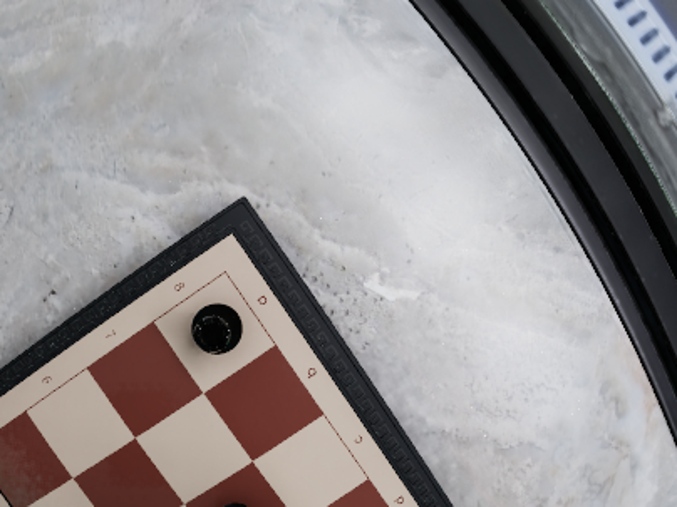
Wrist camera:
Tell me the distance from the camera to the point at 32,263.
roughly 19.3 cm

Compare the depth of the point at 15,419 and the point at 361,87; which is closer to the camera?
the point at 15,419

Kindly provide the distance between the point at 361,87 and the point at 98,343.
roughly 14.4 cm

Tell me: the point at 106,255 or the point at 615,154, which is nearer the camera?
the point at 106,255

